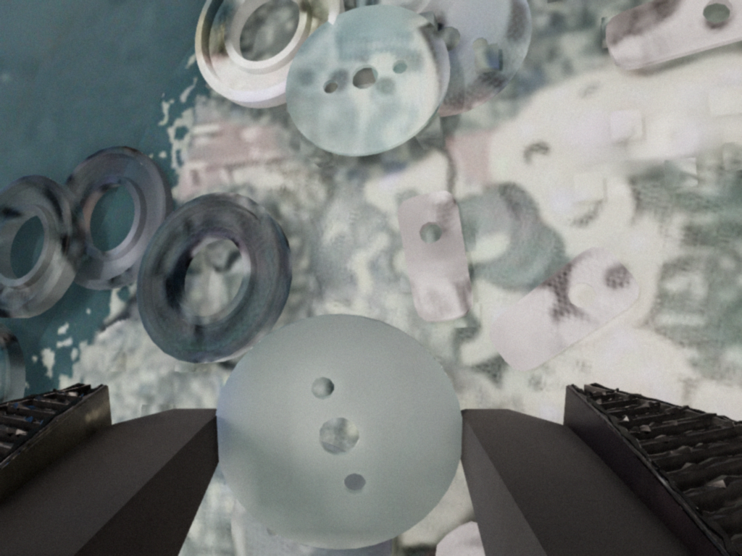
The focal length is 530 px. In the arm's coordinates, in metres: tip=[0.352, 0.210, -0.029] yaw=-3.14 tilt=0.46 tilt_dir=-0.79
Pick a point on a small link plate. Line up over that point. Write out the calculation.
Small link plate: pixel (449, 278)
Going straight down, the gripper lands at: (393, 406)
Offset right in the picture ≈ 0.015 m
Offset up in the picture ≈ 0.031 m
Picture right, in the arm's axes = (cos(yaw), sin(yaw)) = (cos(-3.14), sin(-3.14)) = (-1.000, -0.002)
Picture up, in the arm's axes = (-sin(yaw), cos(yaw)) = (0.002, -1.000)
Move = offset right * picture right + offset up * picture up = 0.015 * (-1.000, -0.002) + 0.031 * (0.002, -1.000) = (-0.015, -0.031) m
New position = tip + move = (0.352, 0.210) + (-0.015, -0.031) = (0.337, 0.179) m
Length of the move = sqrt((-0.015)^2 + (-0.031)^2) = 0.034 m
Lined up before moving (within 0.02 m)? 0.034 >= 0.02, so no
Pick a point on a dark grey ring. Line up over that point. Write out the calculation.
Dark grey ring: pixel (153, 300)
Going straight down, the gripper lands at: (393, 406)
Offset right in the picture ≈ -0.069 m
Offset up in the picture ≈ 0.028 m
Picture right, in the arm's axes = (cos(yaw), sin(yaw)) = (cos(-3.14), sin(-3.14)) = (-1.000, -0.002)
Picture up, in the arm's axes = (-sin(yaw), cos(yaw)) = (0.002, -1.000)
Move = offset right * picture right + offset up * picture up = -0.069 * (-1.000, -0.002) + 0.028 * (0.002, -1.000) = (0.069, -0.028) m
New position = tip + move = (0.352, 0.210) + (0.069, -0.028) = (0.421, 0.182) m
Length of the move = sqrt(0.069^2 + (-0.028)^2) = 0.074 m
Lined up before moving (within 0.02 m)? 0.074 >= 0.02, so no
